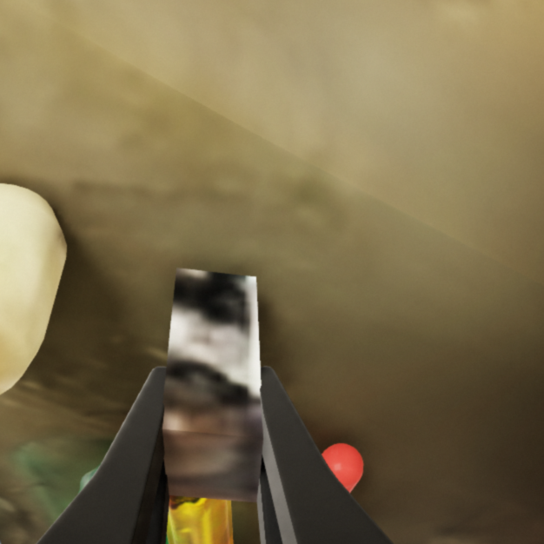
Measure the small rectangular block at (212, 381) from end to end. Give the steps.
Real span ~ 4.5 cm
Edge pixels: (212, 272), (212, 498)
Span in the image = 498 - 272 = 226 px
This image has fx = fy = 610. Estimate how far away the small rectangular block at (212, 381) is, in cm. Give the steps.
Distance = focal length * real span / span in the image = 610 * 4.5 / 226 = 12.1 cm
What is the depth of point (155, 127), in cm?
11.8
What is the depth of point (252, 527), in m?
0.211
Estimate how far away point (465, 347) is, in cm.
15.3
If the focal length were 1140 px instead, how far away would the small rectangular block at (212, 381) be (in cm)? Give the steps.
Distance = focal length * real span / span in the image = 1140 * 4.5 / 226 = 22.7 cm
